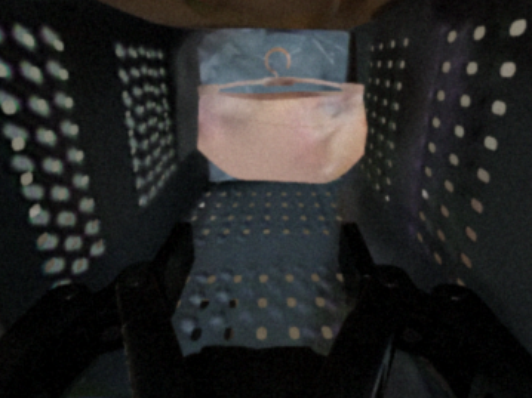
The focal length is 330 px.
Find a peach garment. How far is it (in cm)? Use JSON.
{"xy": [236, 142], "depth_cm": 59.5}
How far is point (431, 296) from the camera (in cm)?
10.2
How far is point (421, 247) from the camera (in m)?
0.406
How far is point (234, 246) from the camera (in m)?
0.477
